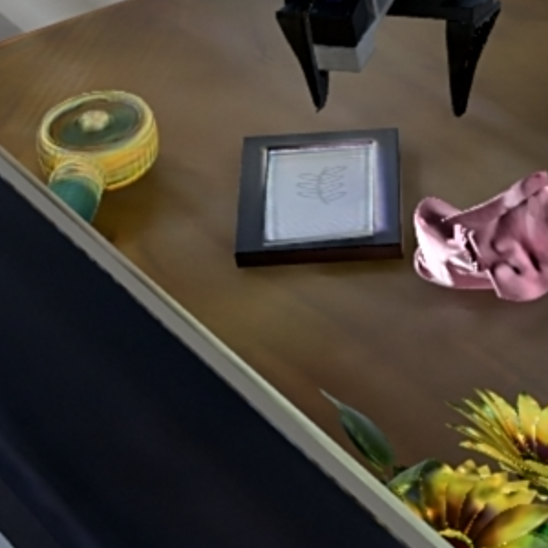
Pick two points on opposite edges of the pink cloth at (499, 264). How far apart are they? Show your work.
True size ≈ 6.5 cm
Opposite edges: (485, 202), (507, 299)
Size in the image = √((507 − 485)² + (299 − 202)²) = 99 px
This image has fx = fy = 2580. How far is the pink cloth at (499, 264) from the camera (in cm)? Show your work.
Distance = focal length × true size ÷ size in the image = 2580 × 6.5 ÷ 99 = 169.4 cm
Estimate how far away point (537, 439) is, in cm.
126.5
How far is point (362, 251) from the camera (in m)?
1.676
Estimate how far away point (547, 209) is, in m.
1.647
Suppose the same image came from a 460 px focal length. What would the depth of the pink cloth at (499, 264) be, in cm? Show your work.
Distance = focal length × true size ÷ size in the image = 460 × 6.5 ÷ 99 = 30.2 cm
